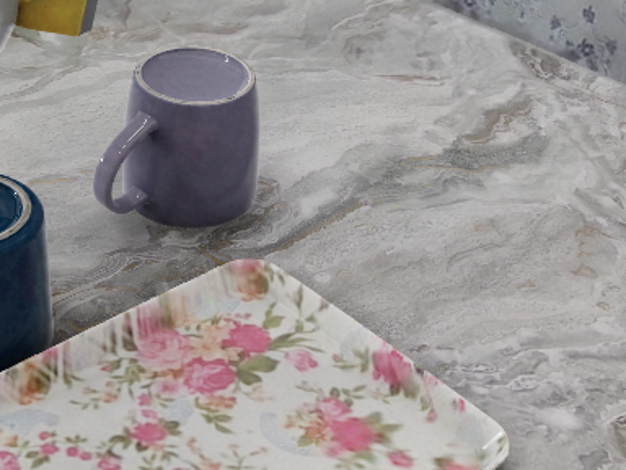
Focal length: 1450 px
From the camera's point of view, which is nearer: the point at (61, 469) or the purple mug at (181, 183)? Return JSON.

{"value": "point at (61, 469)"}

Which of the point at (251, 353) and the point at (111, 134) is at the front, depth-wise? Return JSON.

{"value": "point at (251, 353)"}

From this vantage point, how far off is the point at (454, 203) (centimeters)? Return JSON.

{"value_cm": 95.0}

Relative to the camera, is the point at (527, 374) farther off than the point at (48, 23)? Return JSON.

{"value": true}

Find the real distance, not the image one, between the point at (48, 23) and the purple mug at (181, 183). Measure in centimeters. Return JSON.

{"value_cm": 19.0}

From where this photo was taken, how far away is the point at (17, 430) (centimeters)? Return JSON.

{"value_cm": 73.8}

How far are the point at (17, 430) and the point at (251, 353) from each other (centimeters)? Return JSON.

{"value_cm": 13.8}

